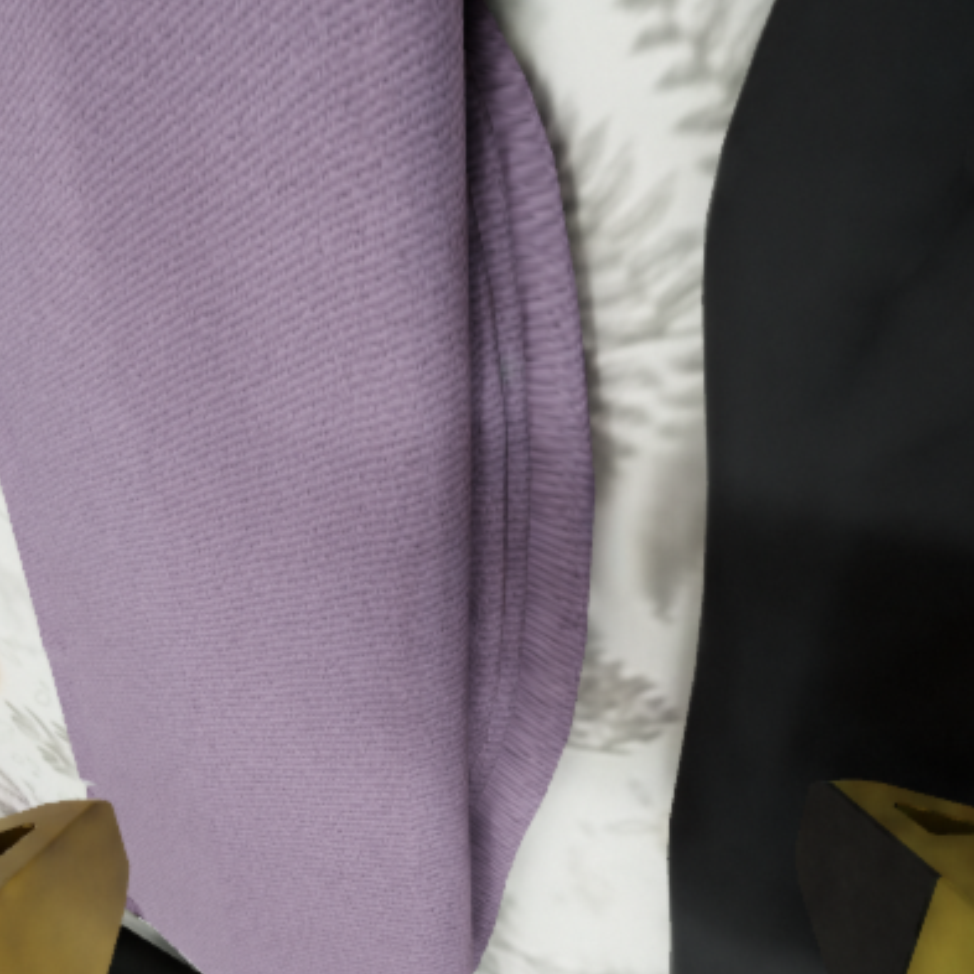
Operator: Figure out the three-component gripper-frame offset to the purple folded cloth located at (154, 100). Round it.
Robot: Left: 4 cm, up: 7 cm and forward: 6 cm.
Operator: Figure out the three-component gripper-frame offset to the spot at (682, 618). Round it.
Robot: Right: 3 cm, up: 1 cm and forward: 3 cm.
